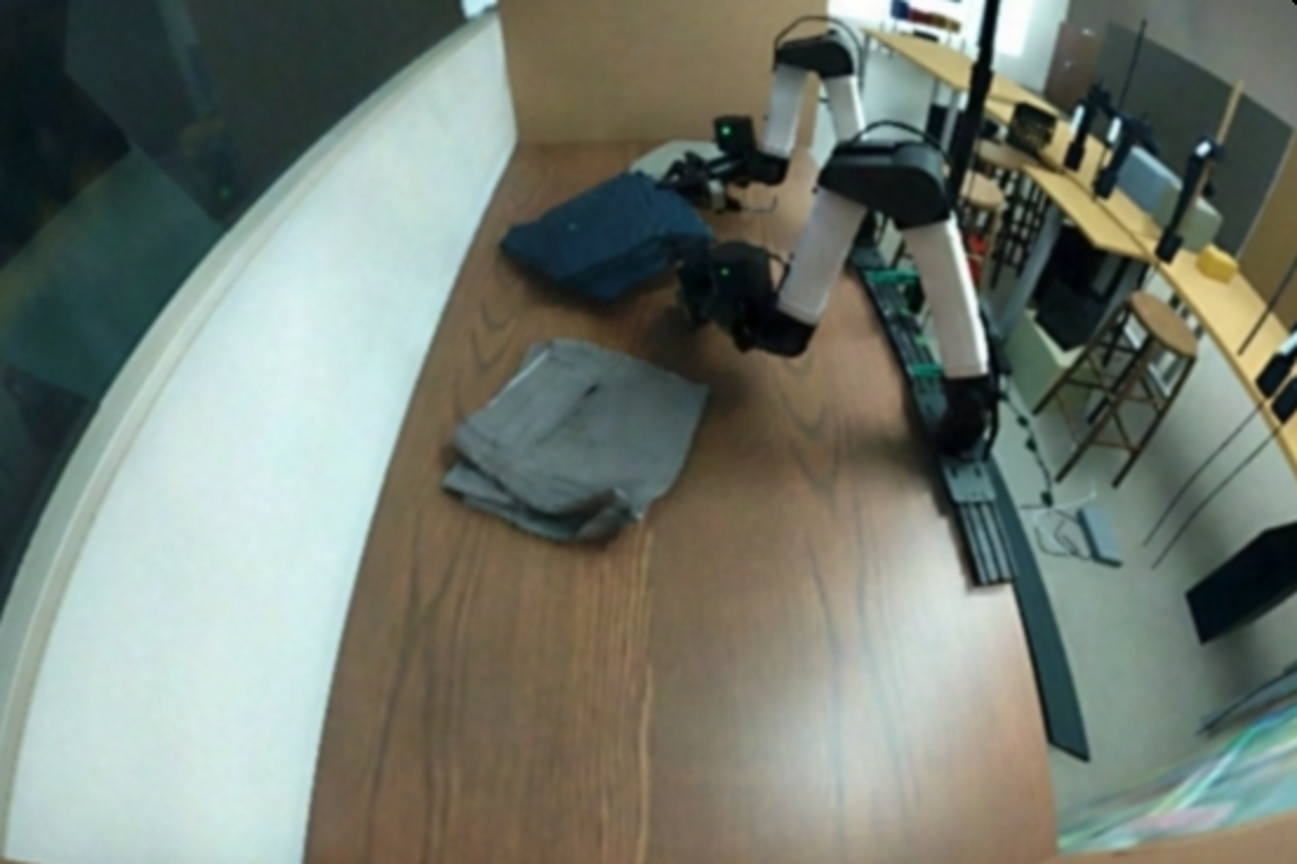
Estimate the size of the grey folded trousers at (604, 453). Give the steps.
Physical size ≈ 26.7 cm
Opposite edges: (485, 409), (675, 479)
Size in pixels = √((675 - 485)² + (479 - 409)²) = 202 px
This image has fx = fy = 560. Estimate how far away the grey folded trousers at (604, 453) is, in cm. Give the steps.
Depth = focal length · physical size / size in pixels = 560 · 26.7 / 202 = 74.0 cm
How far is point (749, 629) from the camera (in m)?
0.56
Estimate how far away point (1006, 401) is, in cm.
168.8
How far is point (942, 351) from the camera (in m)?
0.56
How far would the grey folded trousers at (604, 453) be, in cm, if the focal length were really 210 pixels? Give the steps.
Depth = focal length · physical size / size in pixels = 210 · 26.7 / 202 = 27.8 cm
